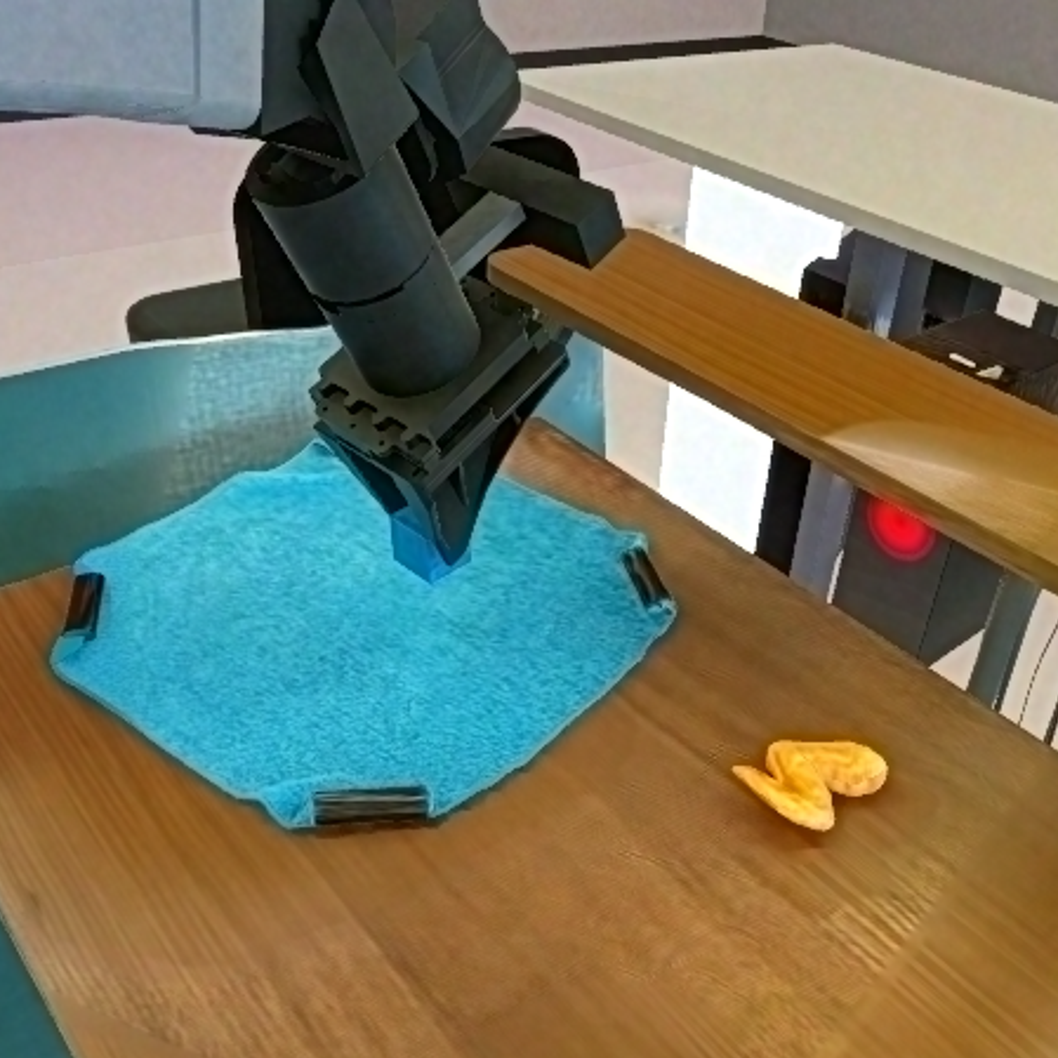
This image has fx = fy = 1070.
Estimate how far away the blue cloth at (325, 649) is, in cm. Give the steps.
Actual size ≈ 28.5 cm
Endpoints: (153, 739), (591, 513)
Apparent size = sqrt((591 - 153)^2 + (739 - 513)^2) = 493 px
Distance from the camera = focal length * actual size / apparent size = 1070 * 28.5 / 493 = 61.9 cm
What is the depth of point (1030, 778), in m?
0.533
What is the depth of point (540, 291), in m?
0.658
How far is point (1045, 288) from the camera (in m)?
1.153
